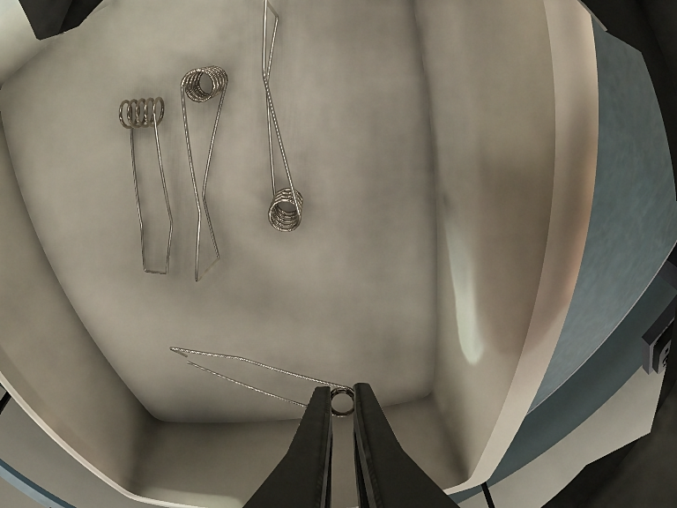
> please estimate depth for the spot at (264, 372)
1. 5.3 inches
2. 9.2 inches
1
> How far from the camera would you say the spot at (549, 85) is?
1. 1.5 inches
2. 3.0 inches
1
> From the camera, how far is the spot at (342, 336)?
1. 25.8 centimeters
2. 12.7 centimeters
2
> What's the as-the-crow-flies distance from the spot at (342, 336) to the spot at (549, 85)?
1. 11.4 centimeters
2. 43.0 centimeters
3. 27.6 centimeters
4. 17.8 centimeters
1
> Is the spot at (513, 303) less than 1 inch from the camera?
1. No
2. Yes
1
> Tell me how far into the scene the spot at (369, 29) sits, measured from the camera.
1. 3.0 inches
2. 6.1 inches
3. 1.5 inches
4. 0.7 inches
1
